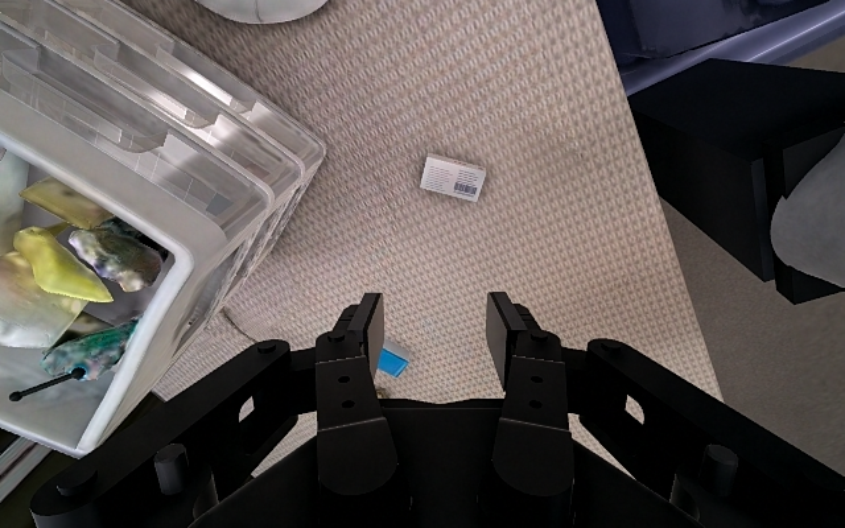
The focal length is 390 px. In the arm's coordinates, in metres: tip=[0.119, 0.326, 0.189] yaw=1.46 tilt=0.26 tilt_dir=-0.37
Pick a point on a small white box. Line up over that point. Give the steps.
Small white box: at (461, 178)
Going straight down, the gripper lands at: (448, 154)
Error right in the picture ≈ 0.012 m
Error up in the picture ≈ -0.018 m
Picture right, in the arm's axes = (cos(yaw), sin(yaw)) = (cos(1.46), sin(1.46)) = (0.111, 0.994)
Picture up, in the arm's axes = (-sin(yaw), cos(yaw)) = (-0.994, 0.111)
Move = error right × picture right + error up × picture up = 0.012 × (0.111, 0.994) + (-0.018) × (-0.994, 0.111) = (0.019, 0.010) m
New position = tip + move = (0.119, 0.326) + (0.019, 0.010) = (0.138, 0.336) m
Length of the move = √(0.019² + 0.010²) = 0.021 m
Lined up before moving (within 0.02 m)? 0.021 ≥ 0.02, so no
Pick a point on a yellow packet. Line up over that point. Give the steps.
Yellow packet: at (70, 279)
Going straight down, the gripper lands at: (448, 154)
Error right in the picture ≈ -0.170 m
Error up in the picture ≈ 0.001 m
Picture right, in the arm's axes = (cos(yaw), sin(yaw)) = (cos(1.46), sin(1.46)) = (0.111, 0.994)
Picture up, in the arm's axes = (-sin(yaw), cos(yaw)) = (-0.994, 0.111)
Move = error right × picture right + error up × picture up = -0.170 × (0.111, 0.994) + 0.001 × (-0.994, 0.111) = (-0.020, -0.169) m
New position = tip + move = (0.119, 0.326) + (-0.020, -0.169) = (0.099, 0.157) m
Length of the move = √((-0.020)² + (-0.169)²) = 0.170 m
Lined up before moving (within 0.02 m)? 0.170 ≥ 0.02, so no
